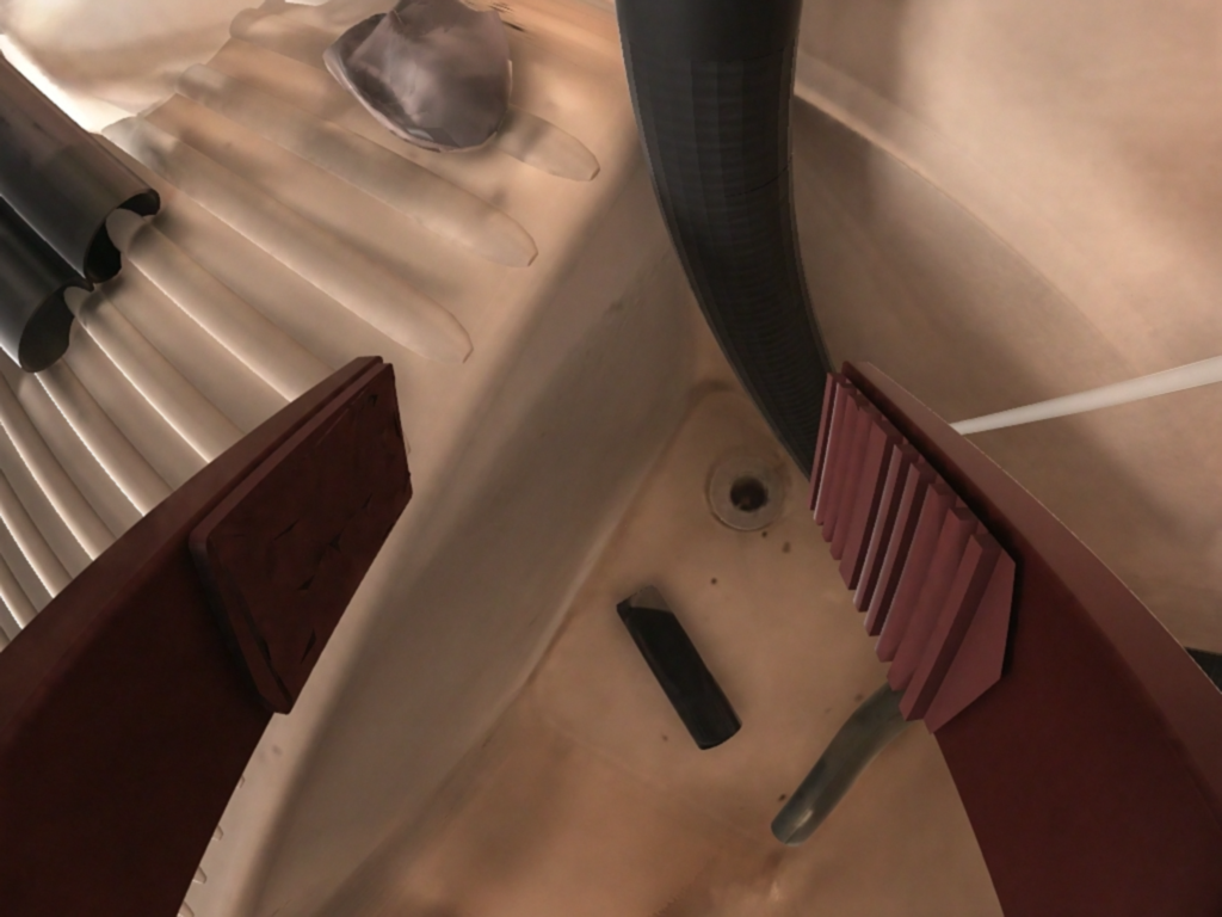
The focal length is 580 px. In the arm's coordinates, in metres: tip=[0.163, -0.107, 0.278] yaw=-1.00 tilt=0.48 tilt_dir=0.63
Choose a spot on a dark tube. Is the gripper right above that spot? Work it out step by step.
Dark tube: pixel (670, 652)
Where the gripper would land: (633, 454)
Gap right in the picture ≈ 0.024 m
Gap up in the picture ≈ -0.125 m
Picture right, in the arm's axes = (cos(yaw), sin(yaw)) = (cos(-1.00), sin(-1.00)) = (0.540, -0.841)
Picture up, in the arm's axes = (-sin(yaw), cos(yaw)) = (0.841, 0.540)
Move = gap right × picture right + gap up × picture up = 0.024 × (0.540, -0.841) + (-0.125) × (0.841, 0.540) = (-0.092, -0.088) m
Goal = tip + move = (0.163, -0.107) + (-0.092, -0.088) = (0.071, -0.195) m
Length of the move = √((-0.092)² + (-0.088)²) = 0.127 m
Lined up (within 0.02 m)? 0.127 ≥ 0.02, so no
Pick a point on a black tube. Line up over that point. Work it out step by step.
Black tube: pixel (54, 197)
Where the gripper would land: (633, 454)
Gap right in the picture ≈ -0.151 m
Gap up in the picture ≈ 0.065 m
Picture right, in the arm's axes = (cos(yaw), sin(yaw)) = (cos(-1.00), sin(-1.00)) = (0.540, -0.841)
Picture up, in the arm's axes = (-sin(yaw), cos(yaw)) = (0.841, 0.540)
Move = gap right × picture right + gap up × picture up = -0.151 × (0.540, -0.841) + 0.065 × (0.841, 0.540) = (-0.027, 0.162) m
Goal = tip + move = (0.163, -0.107) + (-0.027, 0.162) = (0.136, 0.055) m
Length of the move = √((-0.027)² + 0.162²) = 0.164 m
Already lined up (within 0.02 m)? 0.164 ≥ 0.02, so no
